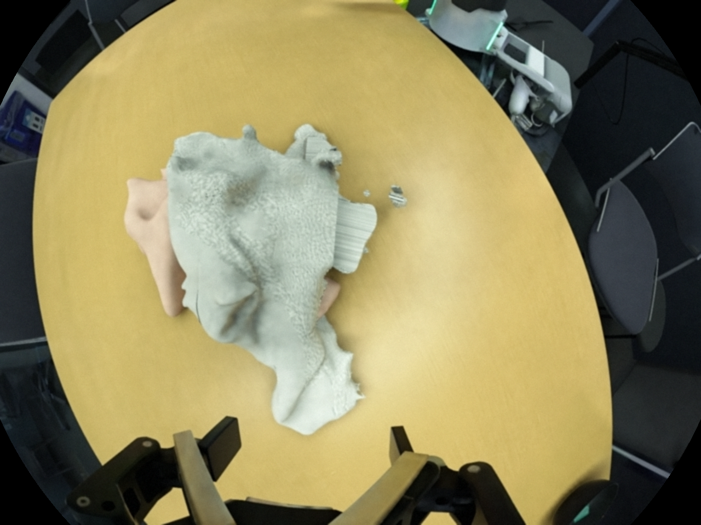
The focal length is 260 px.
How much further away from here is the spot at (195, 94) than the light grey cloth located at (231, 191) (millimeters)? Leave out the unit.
144
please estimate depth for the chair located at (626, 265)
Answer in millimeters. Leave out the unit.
536
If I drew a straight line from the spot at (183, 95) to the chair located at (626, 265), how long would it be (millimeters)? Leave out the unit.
1240
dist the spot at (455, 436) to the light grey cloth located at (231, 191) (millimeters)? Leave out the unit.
352
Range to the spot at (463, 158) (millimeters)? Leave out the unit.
299
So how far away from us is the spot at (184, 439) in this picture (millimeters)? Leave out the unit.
75
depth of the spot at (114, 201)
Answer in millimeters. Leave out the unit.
281
